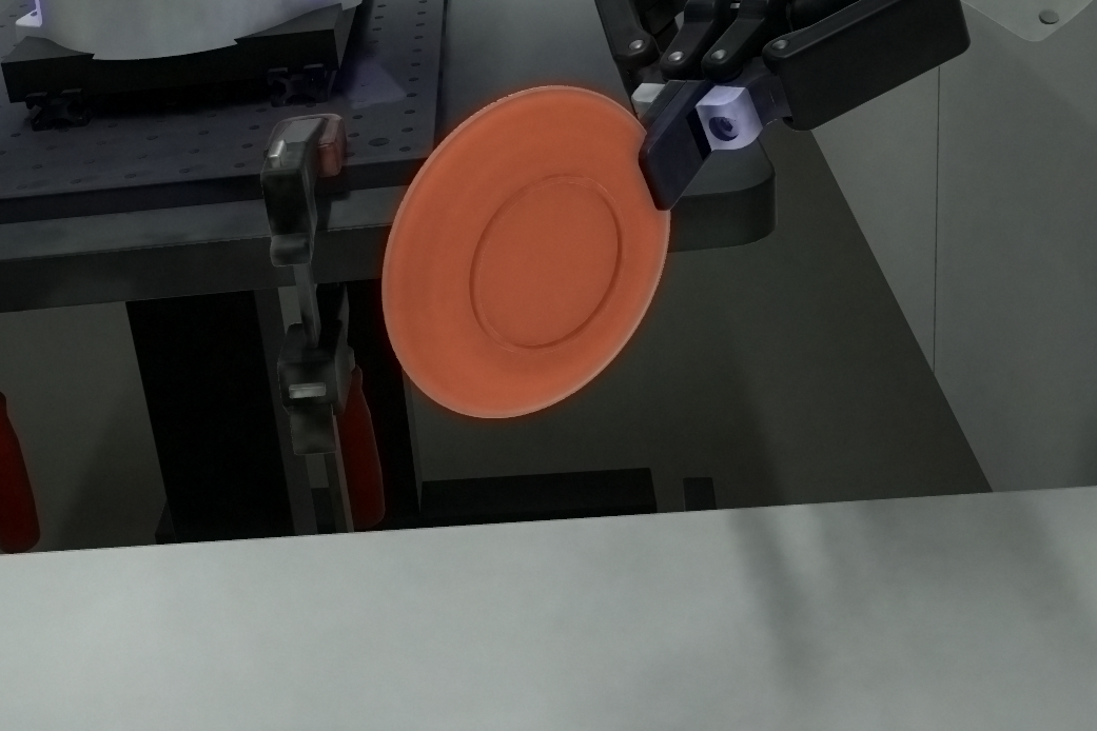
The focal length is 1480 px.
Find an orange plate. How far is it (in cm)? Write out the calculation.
Position in the image: (540, 211)
Edges: (447, 408), (604, 95)
Size in pixels = sqrt((604 - 447)**2 + (408 - 95)**2) = 350 px
Actual size ~ 9.7 cm
Distance = focal length * actual size / size in pixels = 1480 * 9.7 / 350 = 41.0 cm
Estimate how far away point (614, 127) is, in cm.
41.1
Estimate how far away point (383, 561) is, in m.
0.596
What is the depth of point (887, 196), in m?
2.085
